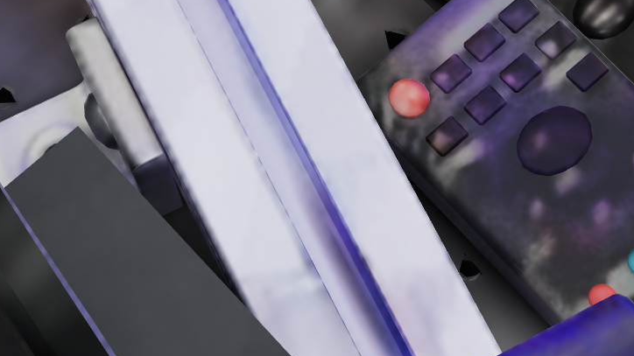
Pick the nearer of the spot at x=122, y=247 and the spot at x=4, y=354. spot at x=4, y=354
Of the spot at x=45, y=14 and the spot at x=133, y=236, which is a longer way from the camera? spot at x=45, y=14
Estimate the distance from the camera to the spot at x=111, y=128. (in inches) 13.2
